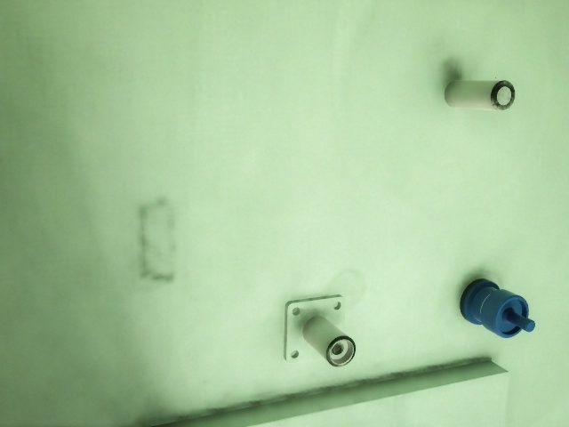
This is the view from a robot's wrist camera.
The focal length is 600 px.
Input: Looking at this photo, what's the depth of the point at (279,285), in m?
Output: 0.159 metres.
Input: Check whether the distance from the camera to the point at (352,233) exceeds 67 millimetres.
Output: Yes.
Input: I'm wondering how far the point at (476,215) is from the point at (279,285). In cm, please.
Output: 6.5 centimetres.
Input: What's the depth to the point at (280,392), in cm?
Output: 16.6 centimetres.
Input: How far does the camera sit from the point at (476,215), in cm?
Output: 18.0 centimetres.
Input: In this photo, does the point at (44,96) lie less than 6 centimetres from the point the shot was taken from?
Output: No.
